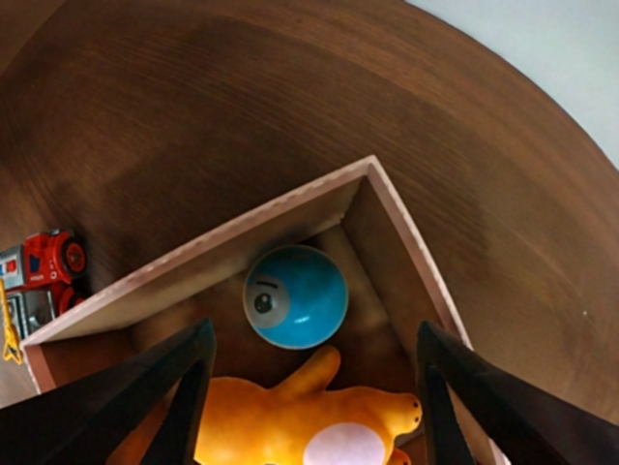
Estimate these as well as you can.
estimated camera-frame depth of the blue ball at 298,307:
13.0 centimeters.
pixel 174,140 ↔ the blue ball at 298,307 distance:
16.8 centimeters.
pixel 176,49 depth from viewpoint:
22.4 centimeters.
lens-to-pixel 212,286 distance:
18.6 centimeters.
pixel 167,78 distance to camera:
21.7 centimeters.
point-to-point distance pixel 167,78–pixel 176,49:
4.0 centimeters.
